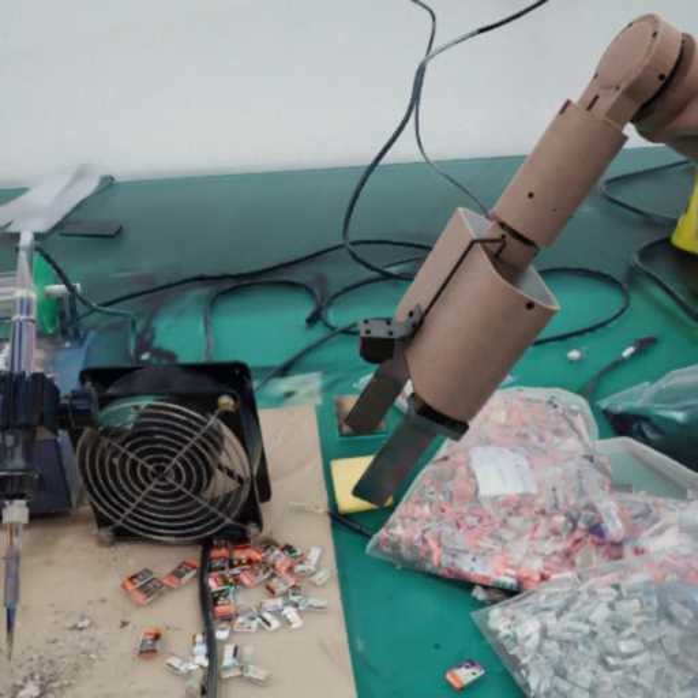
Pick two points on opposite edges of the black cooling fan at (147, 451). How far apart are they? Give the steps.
True span ≈ 12.7 cm
Edge pixels: (75, 455), (264, 447)
Apparent span = sqrt((264 - 75)^2 + (455 - 447)^2) = 189 px
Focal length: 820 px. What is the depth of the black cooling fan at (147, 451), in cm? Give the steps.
Distance = focal length * true span / apparent span = 820 * 12.7 / 189 = 55.1 cm
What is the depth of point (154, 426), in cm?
53.7
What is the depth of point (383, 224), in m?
1.195
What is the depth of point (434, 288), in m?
0.575
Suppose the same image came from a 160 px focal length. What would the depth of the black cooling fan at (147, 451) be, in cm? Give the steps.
Distance = focal length * true span / apparent span = 160 * 12.7 / 189 = 10.8 cm
